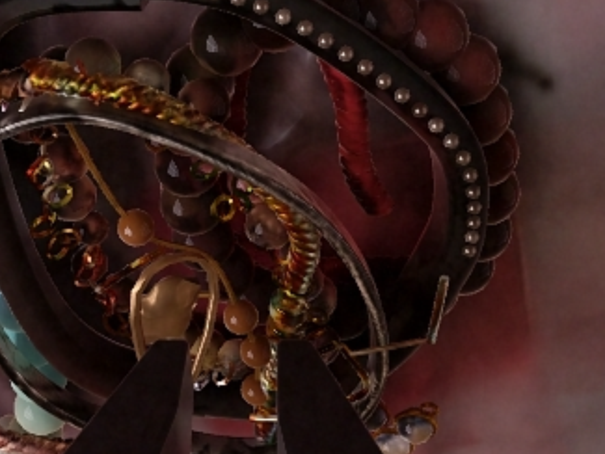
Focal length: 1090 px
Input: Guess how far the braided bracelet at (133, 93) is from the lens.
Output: Somewhere near 133 mm.
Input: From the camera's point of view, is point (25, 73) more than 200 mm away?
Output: no
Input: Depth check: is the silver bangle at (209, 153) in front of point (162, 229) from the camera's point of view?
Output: yes
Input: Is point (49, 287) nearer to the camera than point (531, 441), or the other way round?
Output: Point (49, 287), by the look of it.
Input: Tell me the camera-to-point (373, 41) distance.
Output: The depth is 131 mm.
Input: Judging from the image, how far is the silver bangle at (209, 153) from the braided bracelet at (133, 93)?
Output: It comes to 12 mm.
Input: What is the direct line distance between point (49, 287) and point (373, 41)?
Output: Best guess: 63 mm.
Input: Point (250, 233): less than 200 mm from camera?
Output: yes
